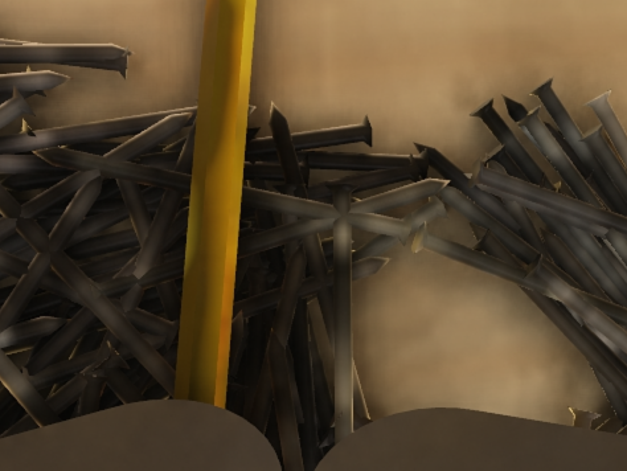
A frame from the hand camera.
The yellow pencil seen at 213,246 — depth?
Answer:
12.4 centimetres
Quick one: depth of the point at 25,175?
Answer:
13.0 centimetres
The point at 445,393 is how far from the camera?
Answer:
14.2 centimetres
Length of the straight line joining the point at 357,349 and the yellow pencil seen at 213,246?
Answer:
2.8 centimetres
